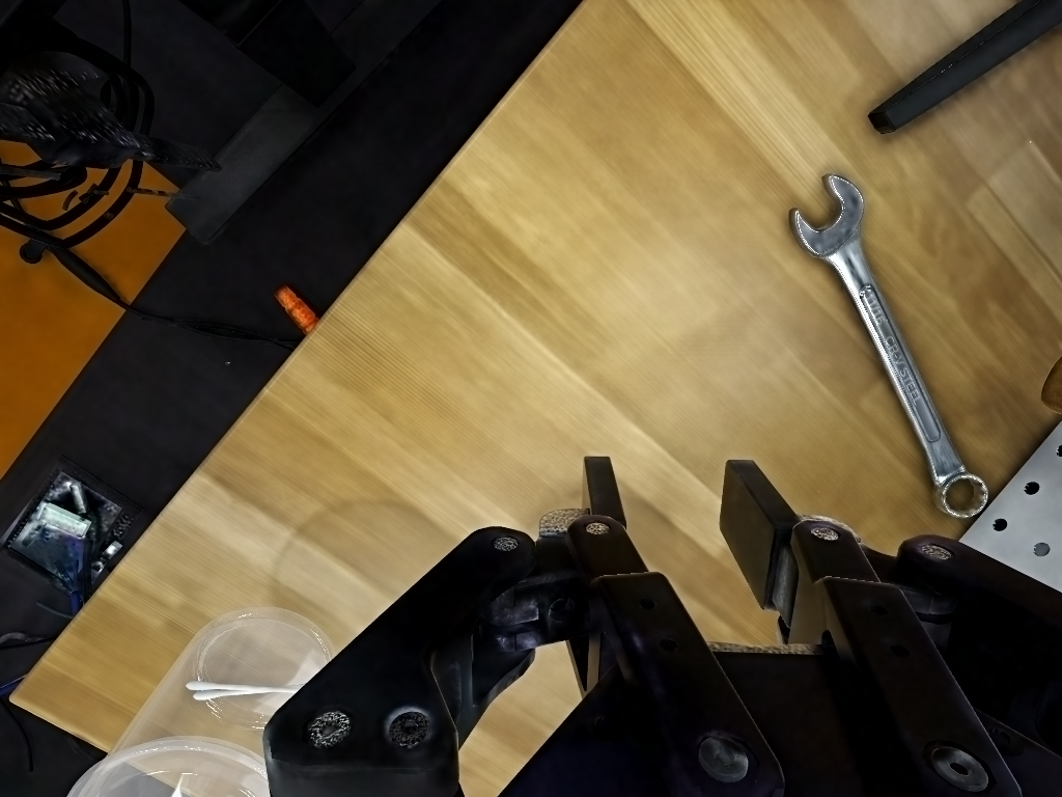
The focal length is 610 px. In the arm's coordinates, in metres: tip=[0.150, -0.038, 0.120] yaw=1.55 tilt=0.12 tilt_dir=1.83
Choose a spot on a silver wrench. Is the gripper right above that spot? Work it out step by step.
Silver wrench: at (854, 273)
Where the gripper would land: (580, 365)
Error right in the picture ≈ 0.132 m
Error up in the picture ≈ 0.048 m
Picture right, in the arm's axes = (cos(yaw), sin(yaw)) = (cos(1.55), sin(1.55)) = (0.021, 1.000)
Picture up, in the arm's axes = (-sin(yaw), cos(yaw)) = (-1.000, 0.021)
Move = error right × picture right + error up × picture up = 0.132 × (0.021, 1.000) + 0.048 × (-1.000, 0.021) = (-0.045, 0.133) m
New position = tip + move = (0.150, -0.038) + (-0.045, 0.133) = (0.105, 0.095) m
Length of the move = √((-0.045)² + 0.133²) = 0.140 m
Lined up (within 0.02 m)? 0.140 ≥ 0.02, so no
